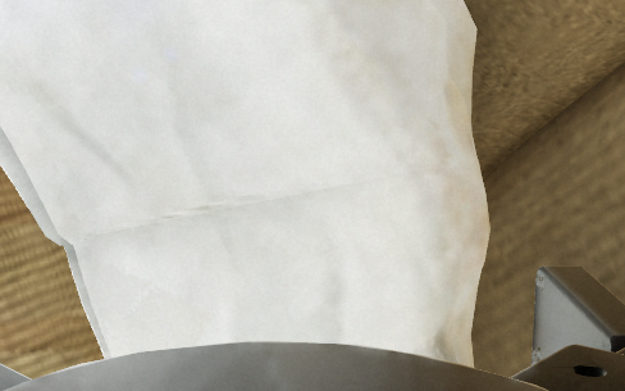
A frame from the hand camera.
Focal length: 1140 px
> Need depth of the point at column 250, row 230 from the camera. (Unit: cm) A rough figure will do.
The camera is 17 cm from the point at column 250, row 230.
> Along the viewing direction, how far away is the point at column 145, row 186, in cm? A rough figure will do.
17 cm.
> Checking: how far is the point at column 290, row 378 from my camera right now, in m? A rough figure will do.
That's 0.05 m.
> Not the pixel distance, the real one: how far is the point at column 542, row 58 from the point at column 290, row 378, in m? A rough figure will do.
It comes to 0.16 m.
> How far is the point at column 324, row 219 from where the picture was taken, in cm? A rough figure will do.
About 16 cm.
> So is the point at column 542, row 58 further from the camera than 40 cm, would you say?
No.
